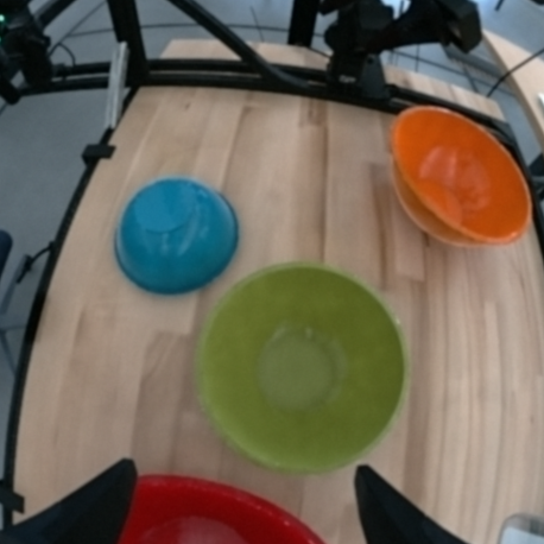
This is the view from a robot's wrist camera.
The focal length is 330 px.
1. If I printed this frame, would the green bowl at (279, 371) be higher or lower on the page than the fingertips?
higher
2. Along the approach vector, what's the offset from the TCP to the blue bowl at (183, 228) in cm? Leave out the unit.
24.0
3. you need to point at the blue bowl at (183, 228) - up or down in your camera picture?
up
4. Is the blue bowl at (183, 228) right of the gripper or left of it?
left
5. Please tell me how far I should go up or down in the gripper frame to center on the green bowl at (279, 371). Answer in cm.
down by 7.2
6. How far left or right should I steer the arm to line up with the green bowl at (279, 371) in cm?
right by 2.1
